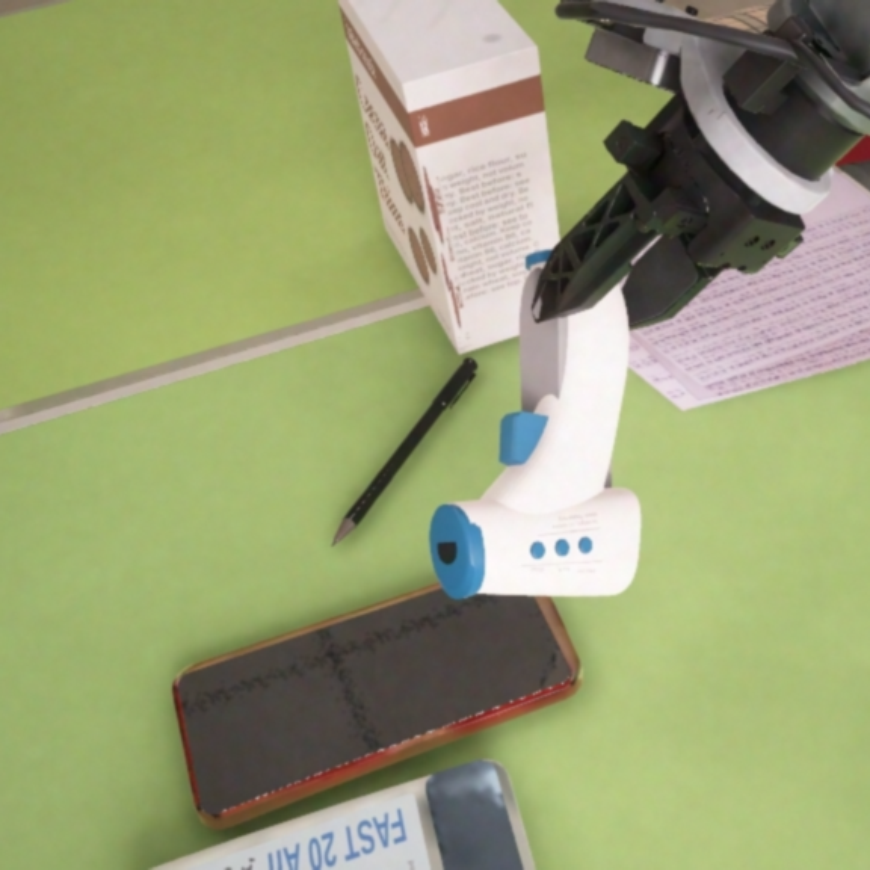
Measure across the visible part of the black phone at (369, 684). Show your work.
Physical size ≈ 16.5 cm
Edge pixels: (184, 755), (558, 613)
Apparent size = √((558 − 184)² + (755 − 613)²) = 400 px
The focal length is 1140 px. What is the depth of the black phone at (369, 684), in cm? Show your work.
Distance from the camera = focal length × physical size / apparent size = 1140 × 16.5 / 400 = 47.0 cm
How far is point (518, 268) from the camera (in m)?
0.632
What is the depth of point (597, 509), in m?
0.447
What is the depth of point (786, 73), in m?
0.368
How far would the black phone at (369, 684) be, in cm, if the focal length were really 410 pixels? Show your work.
Distance from the camera = focal length × physical size / apparent size = 410 × 16.5 / 400 = 16.9 cm
